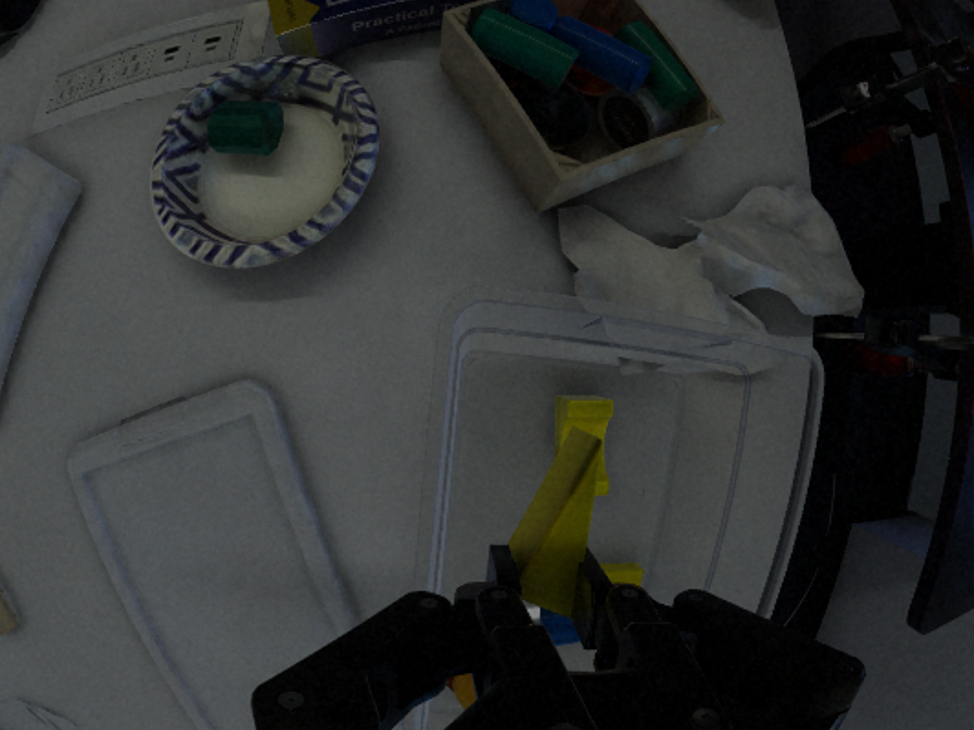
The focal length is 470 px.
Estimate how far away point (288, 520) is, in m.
0.299
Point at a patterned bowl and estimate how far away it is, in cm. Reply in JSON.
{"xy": [297, 198], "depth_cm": 27.0}
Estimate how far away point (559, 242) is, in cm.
28.3
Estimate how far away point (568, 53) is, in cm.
19.6
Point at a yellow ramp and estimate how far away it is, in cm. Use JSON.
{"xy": [542, 564], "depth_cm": 14.3}
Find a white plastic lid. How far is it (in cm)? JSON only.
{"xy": [193, 538], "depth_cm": 30.0}
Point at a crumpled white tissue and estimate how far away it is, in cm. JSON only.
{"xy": [777, 240], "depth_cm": 26.0}
